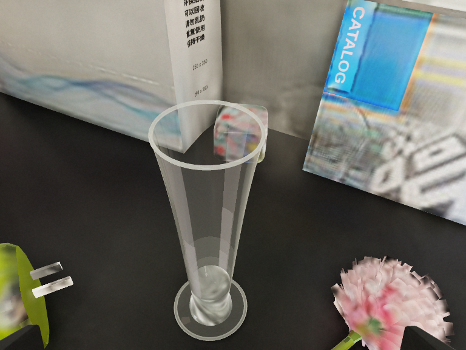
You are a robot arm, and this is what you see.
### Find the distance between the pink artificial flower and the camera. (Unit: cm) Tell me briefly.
It's roughly 21.2 cm from the lens.

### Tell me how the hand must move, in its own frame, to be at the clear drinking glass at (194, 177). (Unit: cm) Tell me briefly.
1.1 cm left, 2.8 cm up and 5.2 cm forward.

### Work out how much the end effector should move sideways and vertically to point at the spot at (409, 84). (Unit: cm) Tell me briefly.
The move is 13.9 cm right and 3.9 cm up.

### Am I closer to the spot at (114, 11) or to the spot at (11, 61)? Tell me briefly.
My pick is the spot at (114, 11).

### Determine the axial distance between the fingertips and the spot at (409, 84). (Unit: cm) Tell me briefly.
That'd be 21.4 cm.

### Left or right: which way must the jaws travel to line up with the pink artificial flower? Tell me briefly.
Right!

